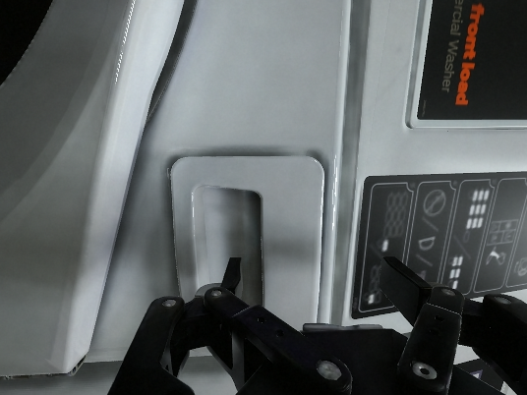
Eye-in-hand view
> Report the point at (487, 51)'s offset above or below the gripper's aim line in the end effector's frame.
Up 13.4 centimetres.
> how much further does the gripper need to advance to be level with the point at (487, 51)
3.0 centimetres.
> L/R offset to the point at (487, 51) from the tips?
Right 11.6 centimetres.
